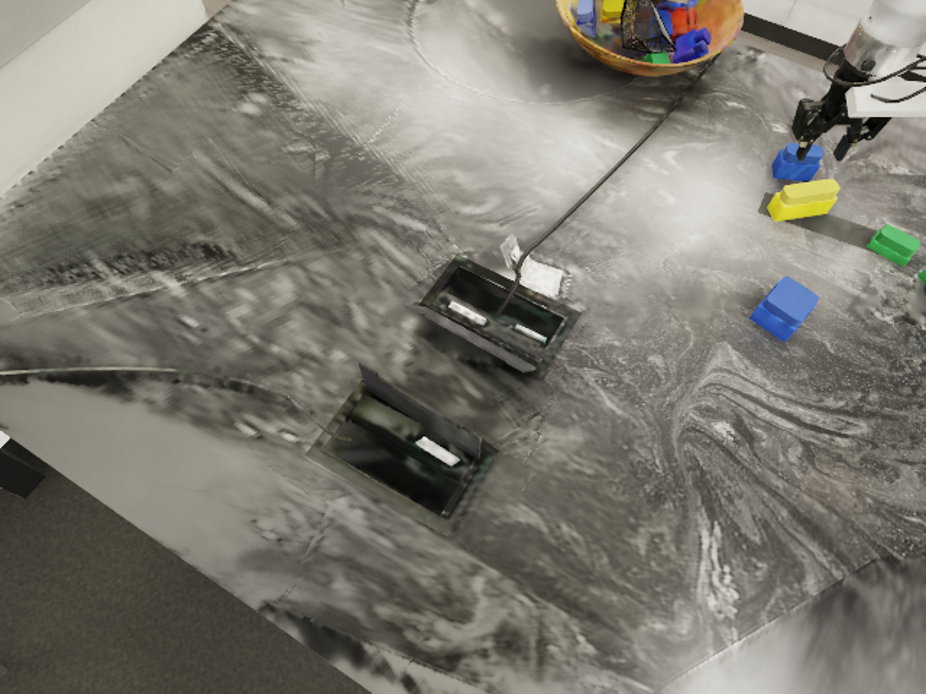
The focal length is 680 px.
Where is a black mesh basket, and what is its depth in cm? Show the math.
Position in the image: (637, 44)
Opposite edges: (621, 26), (665, 26)
Apparent size = 665 - 621 = 44 px
Real size: about 8.3 cm
Distance = focal length * real size / apparent size = 680 * 8.3 / 44 = 128.3 cm
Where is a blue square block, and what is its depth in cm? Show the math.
Position in the image: (796, 307)
Opposite edges: (766, 330), (802, 285)
Apparent size = sqrt((802 - 766)^2 + (330 - 285)^2) = 58 px
Real size: about 8.2 cm
Distance = focal length * real size / apparent size = 680 * 8.2 / 58 = 96.1 cm
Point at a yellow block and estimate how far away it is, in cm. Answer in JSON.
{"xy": [790, 197], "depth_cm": 107.8}
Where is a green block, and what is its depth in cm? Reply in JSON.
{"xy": [907, 245], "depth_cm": 106.0}
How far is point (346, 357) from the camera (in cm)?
100.2
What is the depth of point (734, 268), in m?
1.08
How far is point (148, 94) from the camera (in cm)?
125.5
